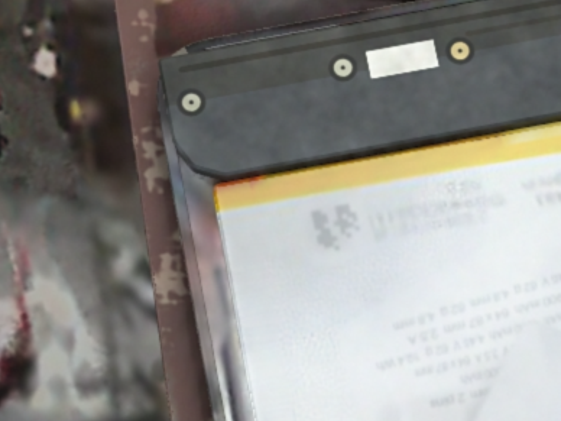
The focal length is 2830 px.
Measured from the camera, the surface at (281, 83) is 15.0 inches away.
In camera coordinates, the surface at (547, 26) has a depth of 15.1 inches.
The distance between the lens and the surface at (476, 187) is 14.9 inches.
